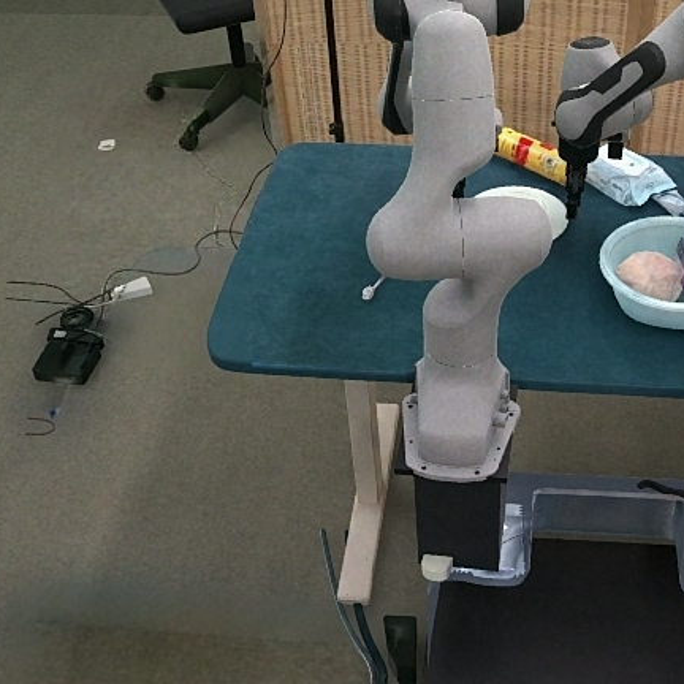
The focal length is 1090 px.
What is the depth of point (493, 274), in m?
1.49
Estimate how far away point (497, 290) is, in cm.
151.3
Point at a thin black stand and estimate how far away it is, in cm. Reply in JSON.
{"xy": [330, 26], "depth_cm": 267.8}
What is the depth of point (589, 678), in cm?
199.4
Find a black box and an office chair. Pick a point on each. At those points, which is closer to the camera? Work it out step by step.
Black box: pixel (65, 363), depth ≈ 290.6 cm
Office chair: pixel (198, 10), depth ≈ 348.5 cm
Comparison: 290.6 < 348.5
Answer: black box
